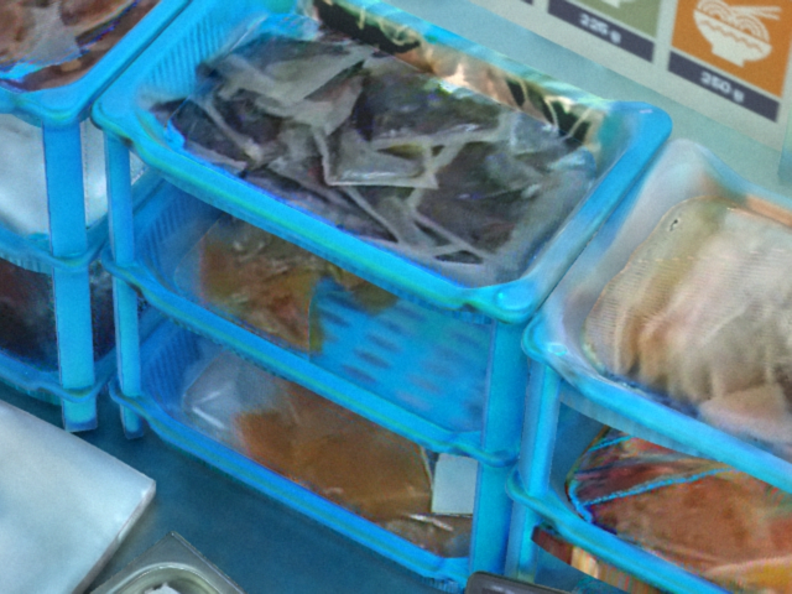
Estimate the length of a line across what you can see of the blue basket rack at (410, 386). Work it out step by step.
True size: about 33.9 cm
Edge pixels: (243, 481), (419, 17)
Size in the image = sqrt((419 - 243)^2 + (481 - 17)^2) = 496 px
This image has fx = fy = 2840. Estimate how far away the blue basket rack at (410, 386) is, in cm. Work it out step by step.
Depth = focal length * true size / size in the image = 2840 * 33.9 / 496 = 194.1 cm
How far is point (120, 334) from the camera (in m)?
1.87
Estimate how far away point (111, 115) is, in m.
1.71
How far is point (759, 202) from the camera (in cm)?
169.6
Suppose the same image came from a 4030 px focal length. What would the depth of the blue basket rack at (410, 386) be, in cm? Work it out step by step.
Depth = focal length * true size / size in the image = 4030 * 33.9 / 496 = 275.4 cm
